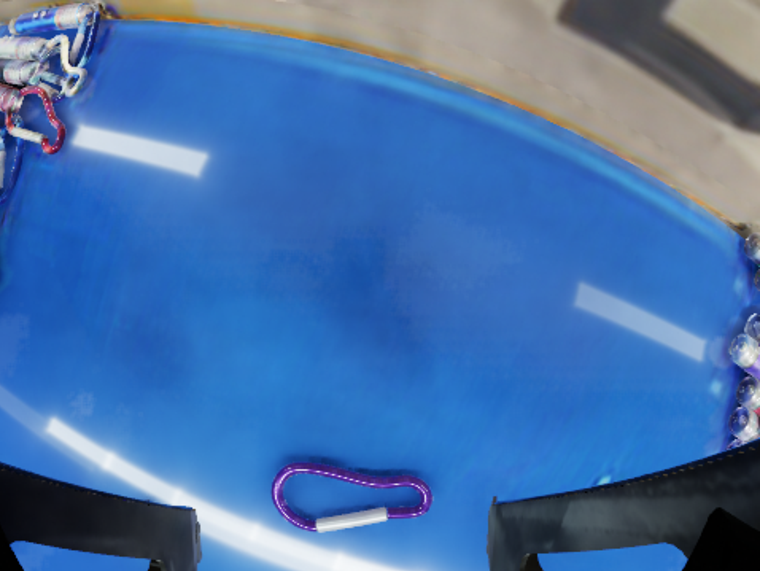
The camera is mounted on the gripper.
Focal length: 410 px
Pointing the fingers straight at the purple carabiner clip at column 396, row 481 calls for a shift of 14 mm to the right and 4 mm up.
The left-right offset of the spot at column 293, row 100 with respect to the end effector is 19 mm to the left.
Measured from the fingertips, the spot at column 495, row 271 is 88 mm away.
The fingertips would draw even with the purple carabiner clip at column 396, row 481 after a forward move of 33 mm.
